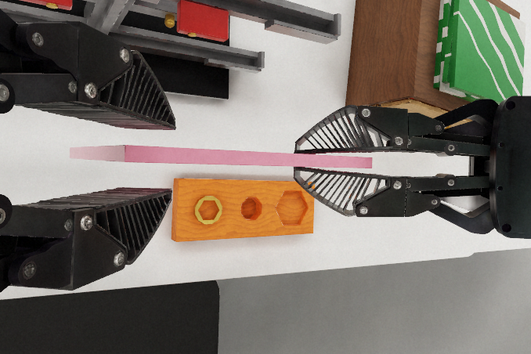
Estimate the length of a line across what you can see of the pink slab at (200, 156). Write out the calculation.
Physical span ≈ 17.9 cm
Endpoints: (69, 150), (371, 165)
Span in pixels = √((371 - 69)² + (165 - 150)²) = 302 px
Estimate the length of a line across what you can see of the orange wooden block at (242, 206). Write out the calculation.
Physical span ≈ 6.6 cm
Endpoints: (242, 237), (243, 180)
Span in pixels = √((243 - 242)² + (237 - 180)²) = 57 px
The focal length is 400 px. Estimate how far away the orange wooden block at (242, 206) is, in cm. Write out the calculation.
Distance = focal length × physical span / span in pixels = 400 × 6.6 / 57 = 46.3 cm
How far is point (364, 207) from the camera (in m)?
0.249
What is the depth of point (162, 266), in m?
0.424
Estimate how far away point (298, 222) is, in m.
0.506
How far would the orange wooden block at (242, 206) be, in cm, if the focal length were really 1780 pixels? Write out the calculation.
Distance = focal length × physical span / span in pixels = 1780 × 6.6 / 57 = 206.1 cm
